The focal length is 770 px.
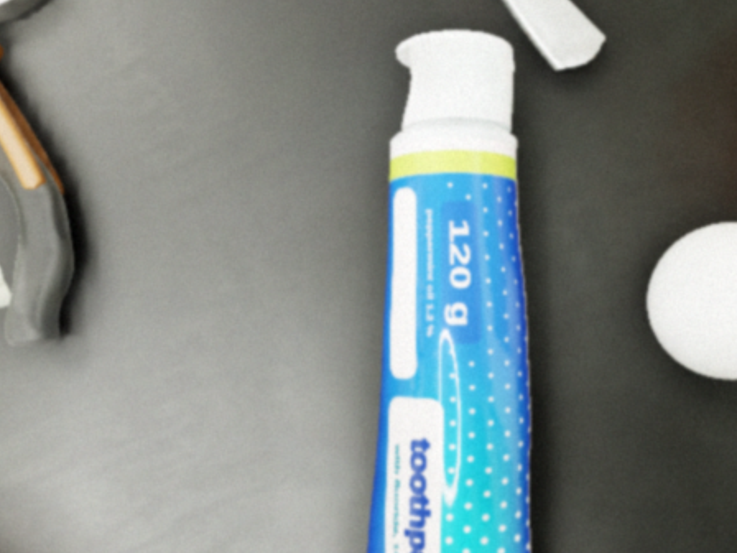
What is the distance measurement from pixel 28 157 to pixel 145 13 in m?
0.055

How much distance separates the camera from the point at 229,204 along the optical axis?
0.224 metres

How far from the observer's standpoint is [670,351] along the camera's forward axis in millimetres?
193

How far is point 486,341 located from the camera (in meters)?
0.184

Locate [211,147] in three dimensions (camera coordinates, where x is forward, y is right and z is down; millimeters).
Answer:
(226, -45, -37)

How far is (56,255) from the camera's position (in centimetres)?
21.1

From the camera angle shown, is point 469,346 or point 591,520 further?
point 591,520

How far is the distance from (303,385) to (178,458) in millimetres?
41

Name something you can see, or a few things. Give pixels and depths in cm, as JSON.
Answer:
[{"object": "white ball", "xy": [732, 275], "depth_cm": 17.6}, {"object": "toothpaste tube", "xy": [446, 458], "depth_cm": 18.5}]

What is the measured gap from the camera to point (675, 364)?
213 millimetres

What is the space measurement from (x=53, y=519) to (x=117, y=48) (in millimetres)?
136

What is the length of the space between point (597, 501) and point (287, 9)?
6.54 inches

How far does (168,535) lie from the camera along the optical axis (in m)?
0.215

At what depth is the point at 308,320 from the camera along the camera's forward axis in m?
0.220

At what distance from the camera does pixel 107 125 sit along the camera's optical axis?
0.228 meters

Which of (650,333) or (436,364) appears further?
(650,333)

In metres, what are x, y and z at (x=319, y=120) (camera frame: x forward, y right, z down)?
(0.225, -0.014, -0.045)

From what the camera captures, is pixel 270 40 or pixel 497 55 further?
pixel 270 40
